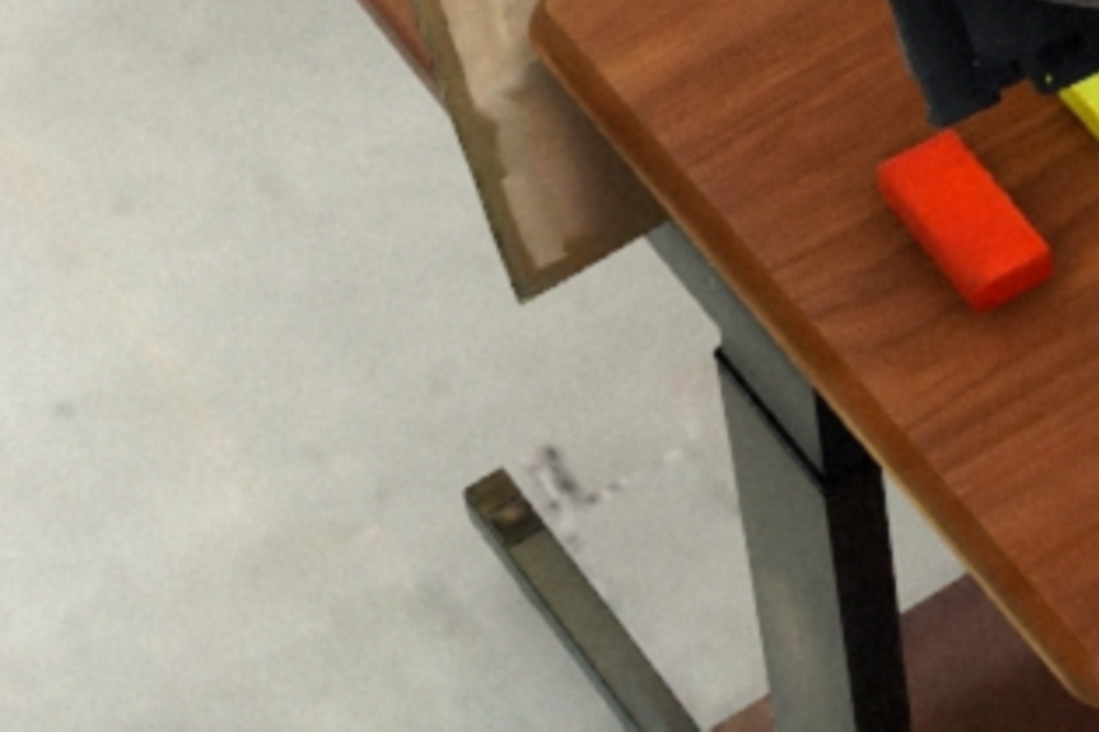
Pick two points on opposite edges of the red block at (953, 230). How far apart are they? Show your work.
Actual size: about 3.0 cm
Endpoints: (928, 251), (1000, 193)
Apparent size = sqrt((1000 - 928)^2 + (251 - 193)^2) = 92 px
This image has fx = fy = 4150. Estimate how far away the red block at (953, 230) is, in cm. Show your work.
Distance = focal length * actual size / apparent size = 4150 * 3.0 / 92 = 135.3 cm
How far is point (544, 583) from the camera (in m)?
2.10
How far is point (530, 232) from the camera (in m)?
1.51
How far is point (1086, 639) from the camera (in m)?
1.24
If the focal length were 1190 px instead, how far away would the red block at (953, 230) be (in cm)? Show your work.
Distance = focal length * actual size / apparent size = 1190 * 3.0 / 92 = 38.8 cm
